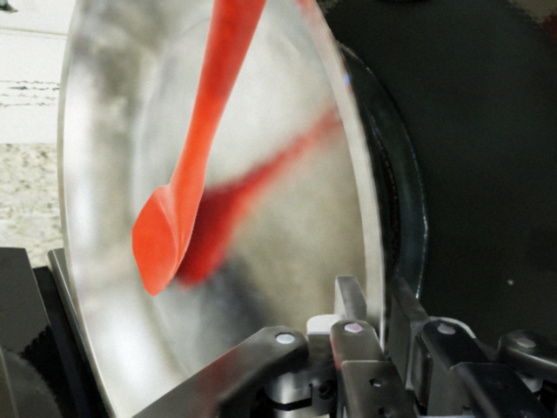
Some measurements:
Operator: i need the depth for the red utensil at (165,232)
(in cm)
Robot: 30.7 centimetres
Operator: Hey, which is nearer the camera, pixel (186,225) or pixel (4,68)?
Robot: Pixel (186,225)
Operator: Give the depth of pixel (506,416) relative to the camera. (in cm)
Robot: 8.2 centimetres
